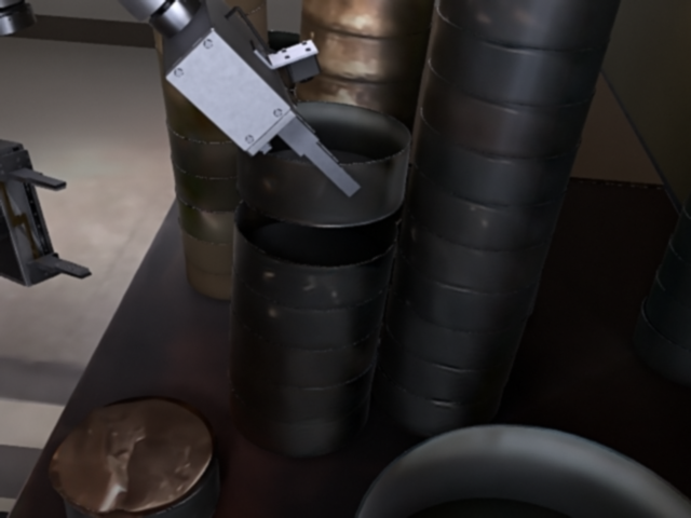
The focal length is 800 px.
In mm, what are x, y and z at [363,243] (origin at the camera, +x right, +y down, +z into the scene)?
(19, -17, 859)

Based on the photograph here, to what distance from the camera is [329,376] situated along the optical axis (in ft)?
2.642

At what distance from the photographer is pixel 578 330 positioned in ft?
3.572

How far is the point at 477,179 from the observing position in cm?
73.0

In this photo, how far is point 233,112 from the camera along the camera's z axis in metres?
0.515

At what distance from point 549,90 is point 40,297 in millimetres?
1973

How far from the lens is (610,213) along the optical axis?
1375mm

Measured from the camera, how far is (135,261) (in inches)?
98.83

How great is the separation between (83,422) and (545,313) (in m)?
0.630

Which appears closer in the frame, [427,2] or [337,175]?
[337,175]

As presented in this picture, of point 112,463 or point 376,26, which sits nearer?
point 112,463

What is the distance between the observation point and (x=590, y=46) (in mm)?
672

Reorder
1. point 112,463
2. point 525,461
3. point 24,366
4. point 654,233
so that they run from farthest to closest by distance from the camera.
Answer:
point 24,366 > point 654,233 > point 112,463 > point 525,461

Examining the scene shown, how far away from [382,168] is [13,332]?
1813 mm

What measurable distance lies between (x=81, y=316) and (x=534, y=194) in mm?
1791

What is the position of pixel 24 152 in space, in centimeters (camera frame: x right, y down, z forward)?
(-35.2, -11.7, 88.3)

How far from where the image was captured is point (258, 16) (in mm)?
887
